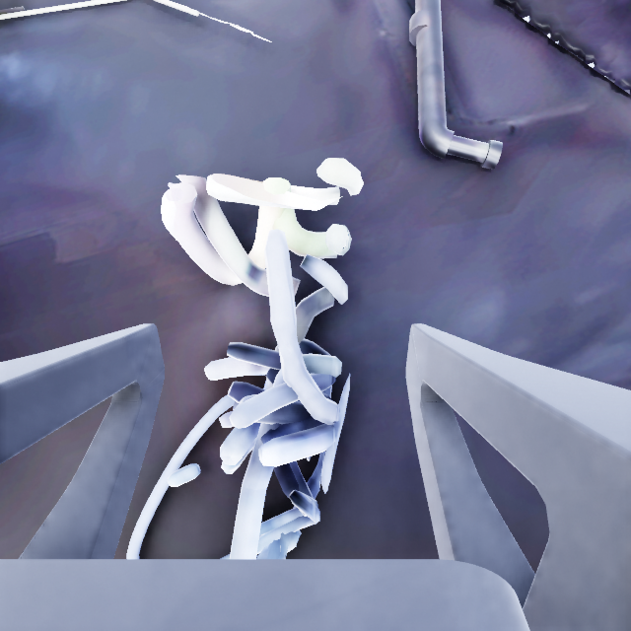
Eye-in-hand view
**Question:** Please estimate how far the spot at 575,64 lies ahead of the gripper tips along its pointing axis.
**Answer:** 0.174m

**Question:** How far left or right should I steer the arm to line up with the spot at 265,146?
**Answer:** Left: 0.016m

**Question:** Which way, and how far, should the hand shift sideways to be centered on the spot at 590,14?
**Answer:** Right: 0.146m

**Question:** In which lateral direction, left or right, does the spot at 575,64 sit relative to the gripper?
**Answer:** Right

